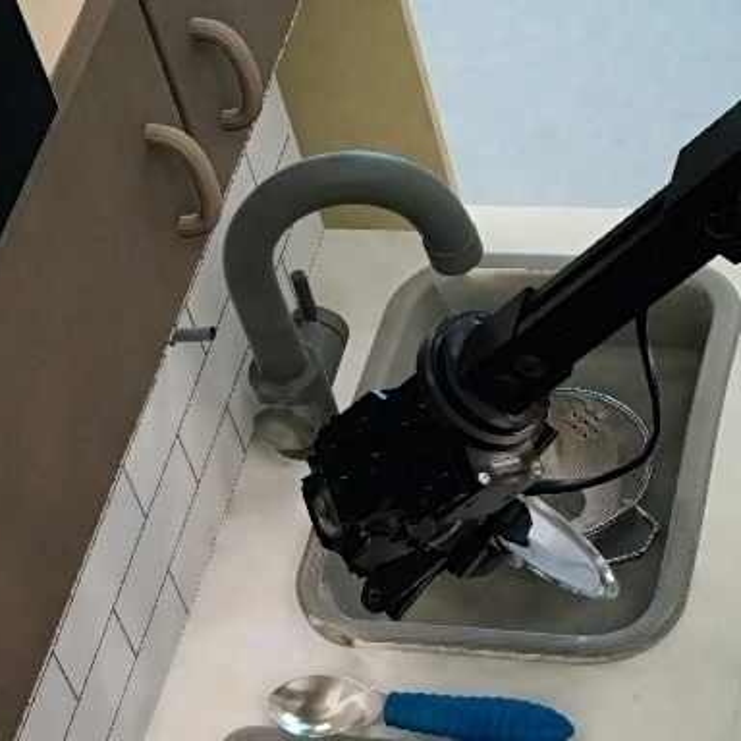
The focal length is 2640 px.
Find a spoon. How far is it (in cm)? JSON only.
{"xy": [448, 713], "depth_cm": 114.8}
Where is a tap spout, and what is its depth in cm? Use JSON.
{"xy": [330, 184], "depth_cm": 115.9}
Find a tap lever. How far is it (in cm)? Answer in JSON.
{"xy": [309, 309], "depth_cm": 128.4}
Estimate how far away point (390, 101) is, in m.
1.306
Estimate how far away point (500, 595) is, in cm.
128.6
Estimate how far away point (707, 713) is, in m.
1.132
